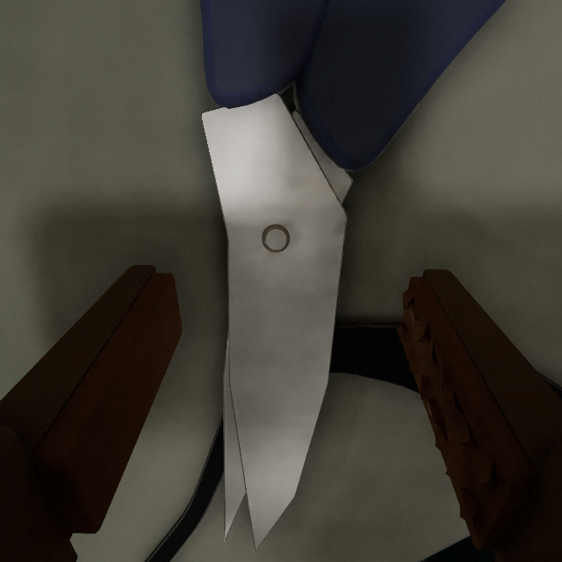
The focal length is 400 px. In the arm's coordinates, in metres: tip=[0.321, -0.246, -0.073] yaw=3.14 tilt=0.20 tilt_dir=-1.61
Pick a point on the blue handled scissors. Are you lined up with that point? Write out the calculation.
Blue handled scissors: pixel (381, 58)
Where the gripper would land: (289, 268)
Offset right in the image ~ 0.016 m
Offset up in the image ~ 0.040 m
Image right, in the arm's axes = (cos(yaw), sin(yaw)) = (cos(3.14), sin(3.14)) = (-1.000, 0.002)
Image up, in the arm's axes = (-sin(yaw), cos(yaw)) = (-0.002, -1.000)
Move = offset right * image right + offset up * image up = 0.016 * (-1.000, 0.002) + 0.040 * (-0.002, -1.000) = (-0.016, -0.040) m
Goal = tip + move = (0.321, -0.246) + (-0.016, -0.040) = (0.305, -0.286) m
Distance to move = sqrt((-0.016)**2 + (-0.040)**2) = 0.043 m
Lined up (within 0.02 m)? 0.043 >= 0.02, so no
